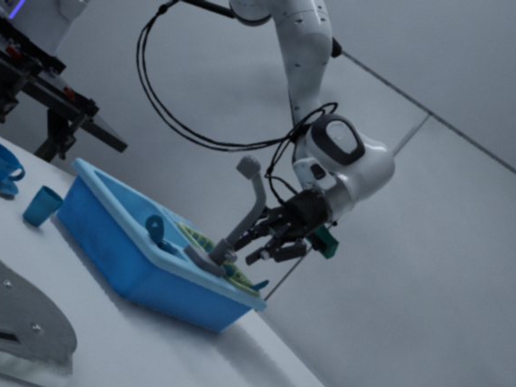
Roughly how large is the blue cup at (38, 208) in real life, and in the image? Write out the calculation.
Actual span ≈ 6.3 cm
Edge pixels: (26, 221), (55, 192)
Span in pixels = sqrt((55 - 26)^2 + (221 - 192)^2) = 41 px
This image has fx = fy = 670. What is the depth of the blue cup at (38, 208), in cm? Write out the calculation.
Distance = focal length * actual span / span in pixels = 670 * 6.3 / 41 = 103.0 cm
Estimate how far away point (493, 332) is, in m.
1.50
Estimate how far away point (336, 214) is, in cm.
123.1
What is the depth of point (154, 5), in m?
2.24
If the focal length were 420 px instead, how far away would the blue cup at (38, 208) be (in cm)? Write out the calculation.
Distance = focal length * actual span / span in pixels = 420 * 6.3 / 41 = 64.5 cm
